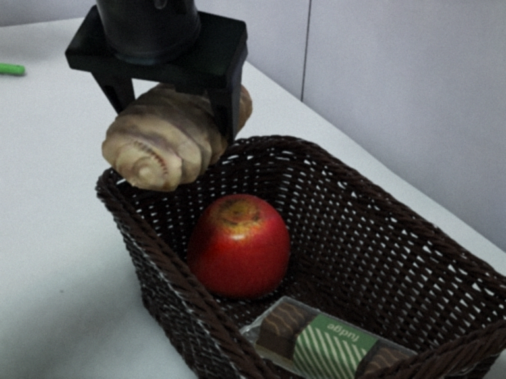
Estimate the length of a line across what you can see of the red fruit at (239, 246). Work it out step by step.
Real size ≈ 8.1 cm
Opposite edges: (227, 297), (252, 196)
Apparent size = √((252 - 227)² + (297 - 196)²) = 104 px
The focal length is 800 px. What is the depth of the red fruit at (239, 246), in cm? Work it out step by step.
Depth = focal length · real size / apparent size = 800 · 8.1 / 104 = 62.3 cm
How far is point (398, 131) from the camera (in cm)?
82.5
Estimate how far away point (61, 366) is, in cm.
57.4
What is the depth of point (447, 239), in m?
0.56
